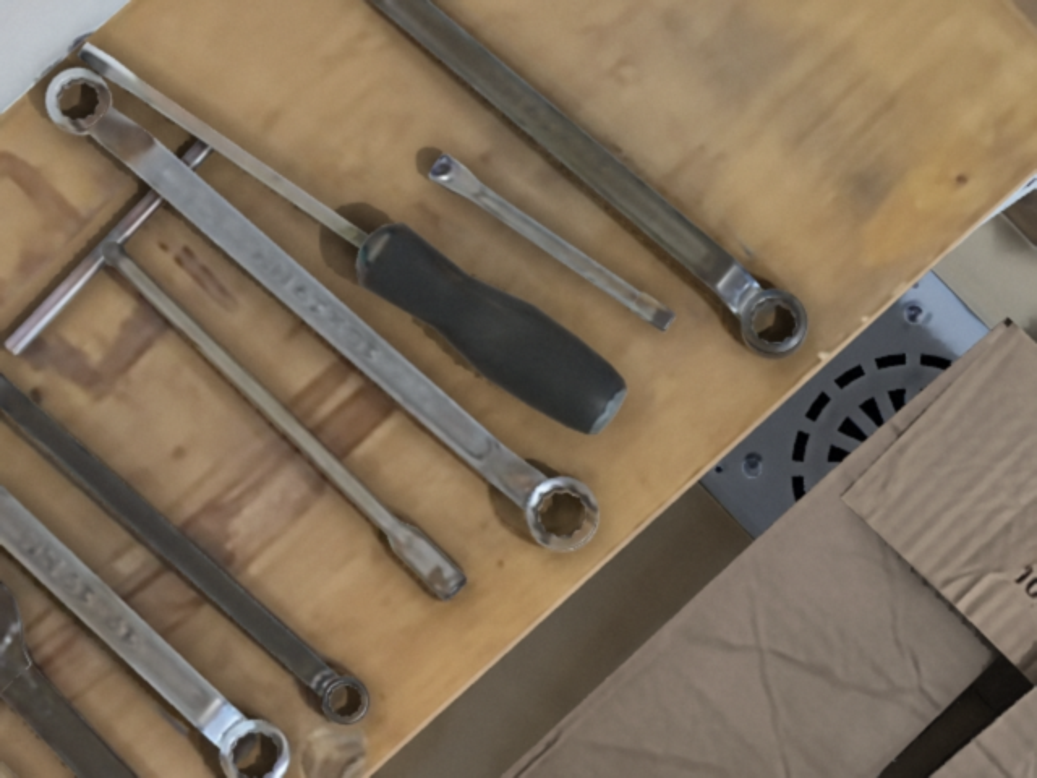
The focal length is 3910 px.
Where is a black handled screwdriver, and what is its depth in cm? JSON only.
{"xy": [444, 289], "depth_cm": 153.5}
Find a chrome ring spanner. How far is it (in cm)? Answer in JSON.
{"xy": [336, 326], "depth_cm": 155.0}
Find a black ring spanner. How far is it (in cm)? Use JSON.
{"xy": [277, 639], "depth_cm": 153.6}
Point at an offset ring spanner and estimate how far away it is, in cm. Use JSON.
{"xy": [742, 303], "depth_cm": 154.7}
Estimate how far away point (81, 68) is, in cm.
157.3
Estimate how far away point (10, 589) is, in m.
1.550
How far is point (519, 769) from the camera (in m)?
1.641
